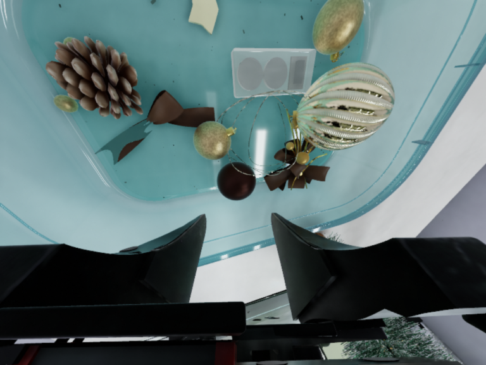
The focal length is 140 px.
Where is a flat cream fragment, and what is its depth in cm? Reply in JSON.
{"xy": [203, 9], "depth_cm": 11.2}
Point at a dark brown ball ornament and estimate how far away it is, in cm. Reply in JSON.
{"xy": [231, 190], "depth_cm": 15.5}
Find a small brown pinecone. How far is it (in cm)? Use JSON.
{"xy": [109, 72], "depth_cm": 8.9}
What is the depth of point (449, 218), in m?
0.53
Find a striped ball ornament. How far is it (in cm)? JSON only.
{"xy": [333, 123], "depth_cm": 12.4}
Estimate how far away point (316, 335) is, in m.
0.06
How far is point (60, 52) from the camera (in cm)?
8.1
